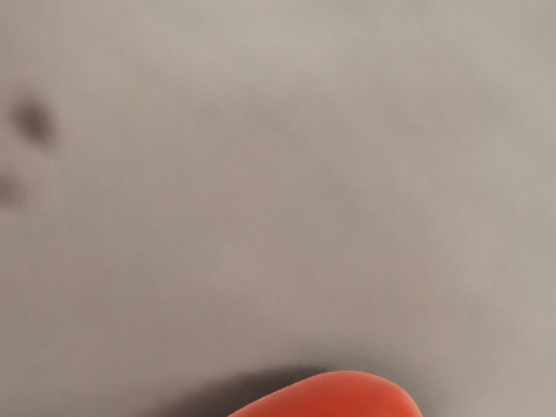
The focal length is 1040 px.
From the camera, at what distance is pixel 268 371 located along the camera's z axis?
0.169m

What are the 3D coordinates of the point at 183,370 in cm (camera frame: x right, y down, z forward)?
(-1.5, 2.6, 16.8)

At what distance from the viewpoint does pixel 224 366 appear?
0.552ft

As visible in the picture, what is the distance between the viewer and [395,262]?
16.4cm

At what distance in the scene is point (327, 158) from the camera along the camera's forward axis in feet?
0.519

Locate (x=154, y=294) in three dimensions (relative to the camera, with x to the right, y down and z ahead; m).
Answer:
(-0.019, 0.014, 0.164)

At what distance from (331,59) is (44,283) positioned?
0.056 meters

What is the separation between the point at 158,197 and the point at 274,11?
0.033m

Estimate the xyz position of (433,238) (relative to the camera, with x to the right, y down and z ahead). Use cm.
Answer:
(2.4, 0.5, 16.3)

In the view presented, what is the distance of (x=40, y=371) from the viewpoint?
16.7 centimetres

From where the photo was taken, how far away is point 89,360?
0.547 ft

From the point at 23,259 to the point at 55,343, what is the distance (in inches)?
0.59

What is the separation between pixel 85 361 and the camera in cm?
16.7

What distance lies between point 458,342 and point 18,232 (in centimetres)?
7.2

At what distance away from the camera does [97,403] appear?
169 mm

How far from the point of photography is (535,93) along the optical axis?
0.514ft

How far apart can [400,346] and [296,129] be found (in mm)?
40

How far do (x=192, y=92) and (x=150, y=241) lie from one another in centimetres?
2.4
